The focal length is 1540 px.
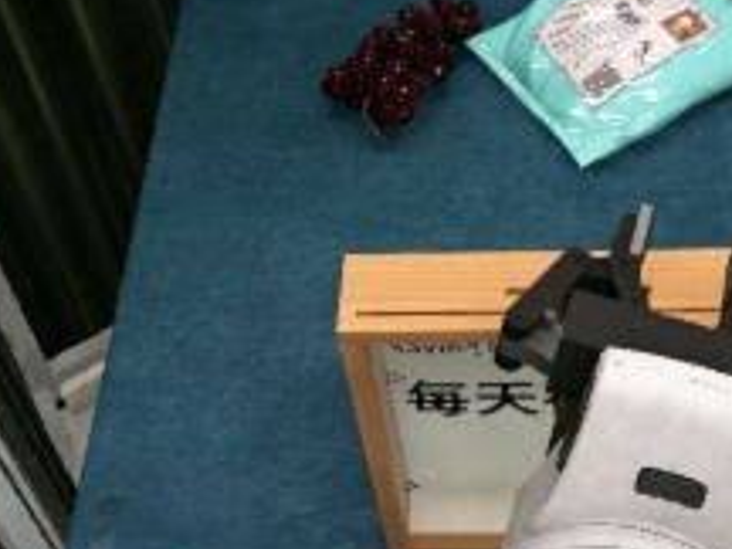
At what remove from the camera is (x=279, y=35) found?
1.188m

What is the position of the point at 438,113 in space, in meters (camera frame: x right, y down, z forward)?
(0.053, -0.117, 1.118)

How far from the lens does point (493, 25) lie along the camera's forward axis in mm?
1167

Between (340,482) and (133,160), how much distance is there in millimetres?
820

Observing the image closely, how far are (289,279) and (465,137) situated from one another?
0.559 feet

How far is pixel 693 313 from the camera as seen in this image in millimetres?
703

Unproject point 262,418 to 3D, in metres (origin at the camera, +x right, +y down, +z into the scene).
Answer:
(-0.065, 0.091, 0.977)

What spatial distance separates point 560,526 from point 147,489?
51.6cm

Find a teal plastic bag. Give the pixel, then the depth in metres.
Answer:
(665,45), 1.083 metres

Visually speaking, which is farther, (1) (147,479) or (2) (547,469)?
(1) (147,479)

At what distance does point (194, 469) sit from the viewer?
3.152ft

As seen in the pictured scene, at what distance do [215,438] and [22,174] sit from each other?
719mm

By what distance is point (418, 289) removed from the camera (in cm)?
73.1

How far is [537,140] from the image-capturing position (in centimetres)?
109.1

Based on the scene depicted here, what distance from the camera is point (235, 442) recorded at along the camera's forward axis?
0.969 meters

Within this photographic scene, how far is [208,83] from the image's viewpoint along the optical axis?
116.6 cm

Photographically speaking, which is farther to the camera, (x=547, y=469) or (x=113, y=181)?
(x=113, y=181)
